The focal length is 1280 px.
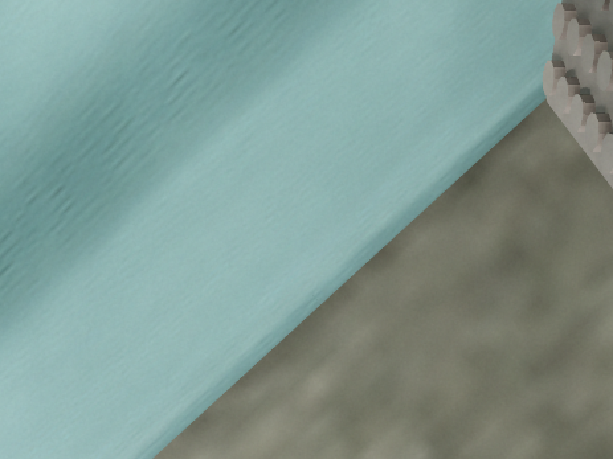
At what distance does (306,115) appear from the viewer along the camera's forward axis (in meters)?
0.19

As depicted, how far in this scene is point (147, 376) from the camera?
0.662ft

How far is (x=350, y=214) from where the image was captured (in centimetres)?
20.0

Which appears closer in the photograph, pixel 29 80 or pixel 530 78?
pixel 29 80

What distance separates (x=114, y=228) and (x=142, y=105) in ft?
0.06

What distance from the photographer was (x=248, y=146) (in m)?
0.19

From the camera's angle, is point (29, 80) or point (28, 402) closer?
point (29, 80)

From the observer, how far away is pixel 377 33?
0.19m

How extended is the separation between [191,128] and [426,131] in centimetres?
3.7

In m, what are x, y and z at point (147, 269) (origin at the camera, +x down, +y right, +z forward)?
(0.006, -0.024, 0.192)

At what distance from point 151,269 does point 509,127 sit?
5.9 centimetres

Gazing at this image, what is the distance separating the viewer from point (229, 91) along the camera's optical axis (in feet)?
0.60

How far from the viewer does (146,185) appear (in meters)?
0.19

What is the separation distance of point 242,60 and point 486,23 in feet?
0.12

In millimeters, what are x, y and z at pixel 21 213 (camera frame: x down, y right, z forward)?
(-2, -42, 184)

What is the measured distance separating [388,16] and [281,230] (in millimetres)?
36

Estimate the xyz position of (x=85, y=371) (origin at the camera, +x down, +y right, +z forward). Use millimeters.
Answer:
(22, -34, 197)

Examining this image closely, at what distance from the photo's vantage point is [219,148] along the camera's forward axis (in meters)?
0.19

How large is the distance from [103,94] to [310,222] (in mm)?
39

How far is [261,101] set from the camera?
186 millimetres
